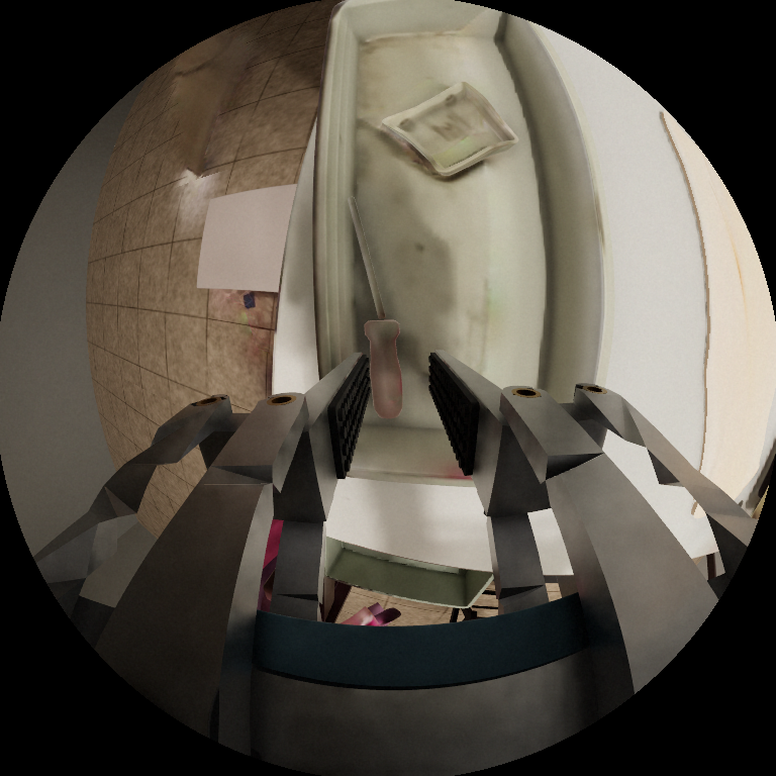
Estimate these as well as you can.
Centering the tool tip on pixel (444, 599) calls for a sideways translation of 6.9 cm right.
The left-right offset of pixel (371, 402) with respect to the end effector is 1.6 cm left.
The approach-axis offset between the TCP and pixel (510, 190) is 1.4 cm.
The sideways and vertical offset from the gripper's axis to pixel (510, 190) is 6.3 cm right and 10.4 cm up.
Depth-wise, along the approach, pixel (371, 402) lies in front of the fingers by 2.9 cm.
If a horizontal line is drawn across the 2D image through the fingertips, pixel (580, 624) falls below it.
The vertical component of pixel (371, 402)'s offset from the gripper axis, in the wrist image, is 2.5 cm down.
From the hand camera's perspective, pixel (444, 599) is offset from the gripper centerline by 32.6 cm down.
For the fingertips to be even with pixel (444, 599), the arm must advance 6.4 cm.
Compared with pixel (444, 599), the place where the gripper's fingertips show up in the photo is higher.
